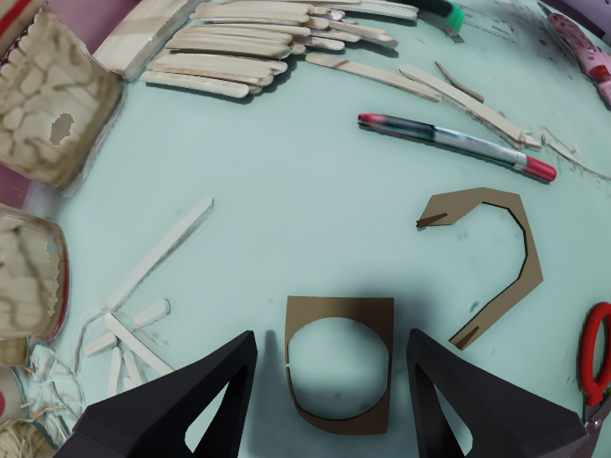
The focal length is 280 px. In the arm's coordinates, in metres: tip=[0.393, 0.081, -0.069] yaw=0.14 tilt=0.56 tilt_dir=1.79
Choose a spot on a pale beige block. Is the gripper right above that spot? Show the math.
Pale beige block: at (145, 34)
Where the gripper would land: (333, 336)
Error right in the image ~ -0.174 m
Error up in the image ~ 0.232 m
Image right, in the arm's axes = (cos(yaw), sin(yaw)) = (cos(0.14), sin(0.14)) = (0.990, 0.140)
Image up, in the arm's axes = (-sin(yaw), cos(yaw)) = (-0.140, 0.990)
Move = error right * image right + error up * image up = -0.174 * (0.990, 0.140) + 0.232 * (-0.140, 0.990) = (-0.205, 0.205) m
Goal = tip + move = (0.393, 0.081) + (-0.205, 0.205) = (0.188, 0.286) m
Length of the move = sqrt((-0.205)**2 + 0.205**2) = 0.290 m
Lined up (within 0.02 m)? 0.290 >= 0.02, so no
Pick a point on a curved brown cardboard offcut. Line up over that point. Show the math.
Curved brown cardboard offcut: at (455, 207)
Where the gripper would land: (333, 336)
Error right in the image ~ 0.060 m
Error up in the image ~ 0.063 m
Image right, in the arm's axes = (cos(yaw), sin(yaw)) = (cos(0.14), sin(0.14)) = (0.990, 0.140)
Image up, in the arm's axes = (-sin(yaw), cos(yaw)) = (-0.140, 0.990)
Move = error right * image right + error up * image up = 0.060 * (0.990, 0.140) + 0.063 * (-0.140, 0.990) = (0.051, 0.071) m
Goal = tip + move = (0.393, 0.081) + (0.051, 0.071) = (0.444, 0.152) m
Length of the move = sqrt(0.051**2 + 0.071**2) = 0.087 m
Lined up before the move (within 0.02 m)? 0.087 >= 0.02, so no
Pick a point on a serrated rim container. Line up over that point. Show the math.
Serrated rim container: at (66, 135)
Where the gripper would land: (333, 336)
Error right in the image ~ -0.203 m
Error up in the image ~ 0.120 m
Image right, in the arm's axes = (cos(yaw), sin(yaw)) = (cos(0.14), sin(0.14)) = (0.990, 0.140)
Image up, in the arm's axes = (-sin(yaw), cos(yaw)) = (-0.140, 0.990)
Move = error right * image right + error up * image up = -0.203 * (0.990, 0.140) + 0.120 * (-0.140, 0.990) = (-0.218, 0.090) m
Goal = tip + move = (0.393, 0.081) + (-0.218, 0.090) = (0.175, 0.171) m
Length of the move = sqrt((-0.218)**2 + 0.090**2) = 0.236 m
Lined up before the move (within 0.02 m)? 0.236 >= 0.02, so no
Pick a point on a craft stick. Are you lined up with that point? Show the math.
Craft stick: at (205, 44)
Where the gripper would land: (333, 336)
Error right in the image ~ -0.094 m
Error up in the image ~ 0.185 m
Image right, in the arm's axes = (cos(yaw), sin(yaw)) = (cos(0.14), sin(0.14)) = (0.990, 0.140)
Image up, in the arm's axes = (-sin(yaw), cos(yaw)) = (-0.140, 0.990)
Move = error right * image right + error up * image up = -0.094 * (0.990, 0.140) + 0.185 * (-0.140, 0.990) = (-0.119, 0.170) m
Goal = tip + move = (0.393, 0.081) + (-0.119, 0.170) = (0.274, 0.251) m
Length of the move = sqrt((-0.119)**2 + 0.170**2) = 0.208 m
Lined up (within 0.02 m)? 0.208 >= 0.02, so no
